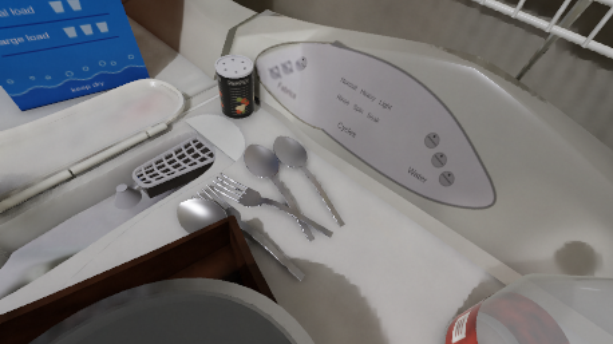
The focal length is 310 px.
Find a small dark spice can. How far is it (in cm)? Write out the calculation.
Pixel: (241, 91)
Edge pixels: (232, 55), (237, 118)
Size in the image = sqrt((237 - 232)**2 + (118 - 55)**2) = 63 px
True size ~ 9.5 cm
Depth = focal length * true size / size in the image = 310 * 9.5 / 63 = 46.7 cm
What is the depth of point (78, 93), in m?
0.460
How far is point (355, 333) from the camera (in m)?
0.314
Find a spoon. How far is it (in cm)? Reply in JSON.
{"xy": [264, 167], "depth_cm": 43.2}
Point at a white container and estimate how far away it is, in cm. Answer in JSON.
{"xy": [123, 115], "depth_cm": 44.2}
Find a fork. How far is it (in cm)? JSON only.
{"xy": [250, 201], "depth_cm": 39.4}
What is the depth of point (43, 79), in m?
0.423
